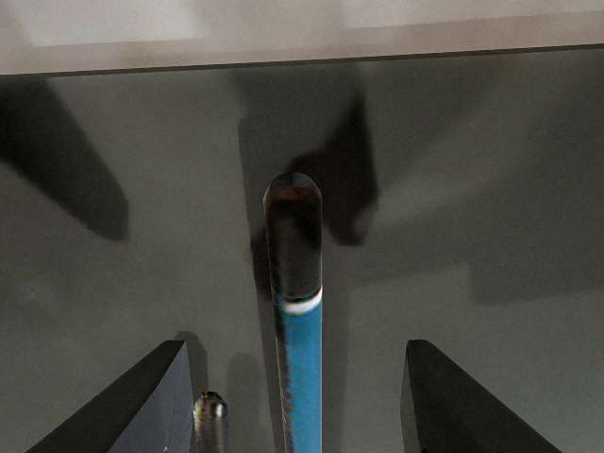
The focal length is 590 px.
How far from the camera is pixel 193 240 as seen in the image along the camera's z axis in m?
0.088

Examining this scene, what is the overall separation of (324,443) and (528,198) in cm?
7.6

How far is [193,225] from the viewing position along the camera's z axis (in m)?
0.086

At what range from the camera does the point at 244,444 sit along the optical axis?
131 mm

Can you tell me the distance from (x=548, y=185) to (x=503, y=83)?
18 millimetres

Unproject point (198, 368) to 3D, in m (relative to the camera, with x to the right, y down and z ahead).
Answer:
(-0.019, 0.027, 0.111)

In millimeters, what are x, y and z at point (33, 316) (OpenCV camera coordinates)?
(-46, 15, 101)

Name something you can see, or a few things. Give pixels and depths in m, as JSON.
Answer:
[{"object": "blue pencil", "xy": [303, 404], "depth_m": 0.104}]

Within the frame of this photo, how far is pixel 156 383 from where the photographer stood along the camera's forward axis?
6.7 centimetres

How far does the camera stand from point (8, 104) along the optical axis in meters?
0.072

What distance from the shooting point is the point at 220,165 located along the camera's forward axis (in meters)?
0.078

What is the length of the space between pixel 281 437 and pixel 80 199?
2.87 inches

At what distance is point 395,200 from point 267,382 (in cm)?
5.1

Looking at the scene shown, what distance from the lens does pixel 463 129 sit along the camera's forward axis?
0.242ft

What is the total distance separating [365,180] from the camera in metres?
0.079

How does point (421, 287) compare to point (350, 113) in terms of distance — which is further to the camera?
point (421, 287)

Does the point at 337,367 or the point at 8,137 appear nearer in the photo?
the point at 8,137

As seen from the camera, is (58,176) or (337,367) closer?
(58,176)
